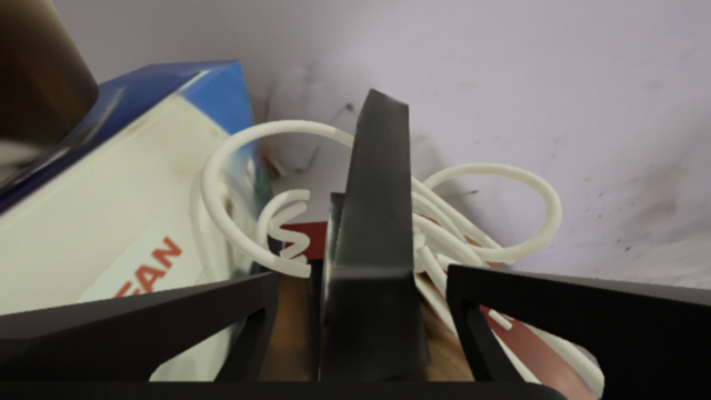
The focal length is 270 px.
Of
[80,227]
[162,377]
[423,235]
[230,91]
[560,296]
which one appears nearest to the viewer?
[560,296]

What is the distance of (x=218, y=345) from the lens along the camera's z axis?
5.68 inches

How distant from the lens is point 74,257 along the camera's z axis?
0.233 feet

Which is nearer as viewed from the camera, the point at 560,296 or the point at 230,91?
the point at 560,296

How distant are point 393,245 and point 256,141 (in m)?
0.175

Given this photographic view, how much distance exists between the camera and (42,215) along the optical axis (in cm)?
6.4

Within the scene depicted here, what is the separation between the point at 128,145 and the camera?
3.58 inches

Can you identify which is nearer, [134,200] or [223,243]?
[134,200]

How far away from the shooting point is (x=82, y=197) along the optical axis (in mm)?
74

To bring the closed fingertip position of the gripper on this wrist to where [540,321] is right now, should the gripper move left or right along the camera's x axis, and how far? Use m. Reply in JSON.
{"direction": "right", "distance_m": 0.033}

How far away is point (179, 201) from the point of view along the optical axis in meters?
0.117

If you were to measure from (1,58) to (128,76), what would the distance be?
11.4cm

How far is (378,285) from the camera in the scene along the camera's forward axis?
0.334ft

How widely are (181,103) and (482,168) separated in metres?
0.163

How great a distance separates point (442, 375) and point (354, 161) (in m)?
0.118

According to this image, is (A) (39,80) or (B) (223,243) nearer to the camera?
(A) (39,80)

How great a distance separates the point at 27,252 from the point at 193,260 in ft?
0.222

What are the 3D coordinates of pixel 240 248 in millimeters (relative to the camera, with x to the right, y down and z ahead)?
(-54, 23, 129)

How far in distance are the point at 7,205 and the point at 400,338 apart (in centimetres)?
13.2

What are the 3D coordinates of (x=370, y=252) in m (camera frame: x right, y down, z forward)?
(0.005, 0.019, 0.099)

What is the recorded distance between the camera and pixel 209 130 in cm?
14.8

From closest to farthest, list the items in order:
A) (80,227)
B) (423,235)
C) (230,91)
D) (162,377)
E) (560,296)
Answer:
(560,296), (80,227), (162,377), (423,235), (230,91)

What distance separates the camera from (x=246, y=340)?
82 millimetres

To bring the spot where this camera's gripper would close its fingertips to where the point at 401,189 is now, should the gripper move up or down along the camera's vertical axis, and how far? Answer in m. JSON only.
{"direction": "up", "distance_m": 0.036}

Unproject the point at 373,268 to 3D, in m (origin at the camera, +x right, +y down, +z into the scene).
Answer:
(0.006, 0.024, 0.095)

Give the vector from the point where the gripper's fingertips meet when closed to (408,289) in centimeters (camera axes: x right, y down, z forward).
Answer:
(1.8, 0.3, 0.2)

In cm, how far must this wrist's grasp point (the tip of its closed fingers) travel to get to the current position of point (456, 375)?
8.6
